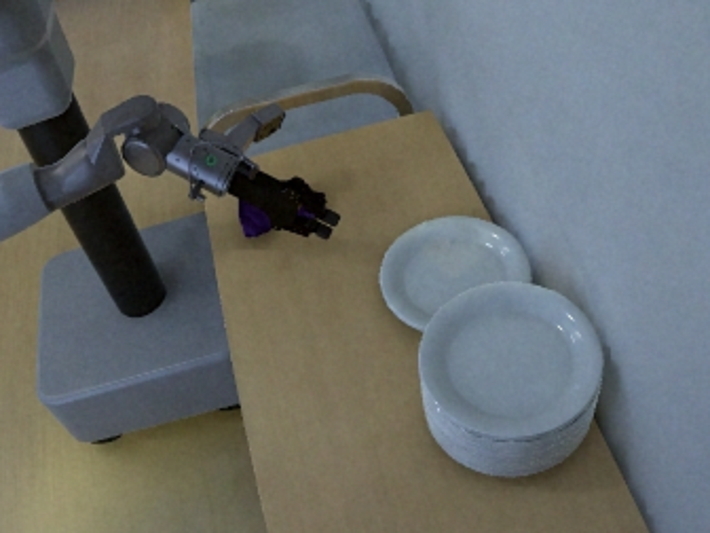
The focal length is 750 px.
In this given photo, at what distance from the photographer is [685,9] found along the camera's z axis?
455 millimetres

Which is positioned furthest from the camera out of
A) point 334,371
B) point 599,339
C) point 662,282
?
point 334,371

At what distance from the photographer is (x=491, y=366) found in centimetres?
79.2

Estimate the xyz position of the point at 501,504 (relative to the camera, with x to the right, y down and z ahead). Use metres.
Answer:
(0.160, 0.262, 0.784)

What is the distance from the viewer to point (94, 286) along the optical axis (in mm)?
1795

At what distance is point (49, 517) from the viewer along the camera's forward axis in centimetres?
168.4

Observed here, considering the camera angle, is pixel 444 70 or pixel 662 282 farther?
pixel 444 70

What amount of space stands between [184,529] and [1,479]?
55.9 centimetres

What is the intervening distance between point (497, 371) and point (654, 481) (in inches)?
8.16

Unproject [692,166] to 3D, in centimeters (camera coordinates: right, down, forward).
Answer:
(24.7, -7.5, 50.8)

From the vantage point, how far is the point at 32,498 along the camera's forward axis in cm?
172.3

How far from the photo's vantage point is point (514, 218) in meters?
1.002

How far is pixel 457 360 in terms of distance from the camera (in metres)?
0.803

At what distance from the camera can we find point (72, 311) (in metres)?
1.751

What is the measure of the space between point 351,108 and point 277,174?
11.81 inches

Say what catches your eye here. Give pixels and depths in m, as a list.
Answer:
- white plate [489, 377]: 0.784 m

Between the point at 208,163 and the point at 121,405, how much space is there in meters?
0.908
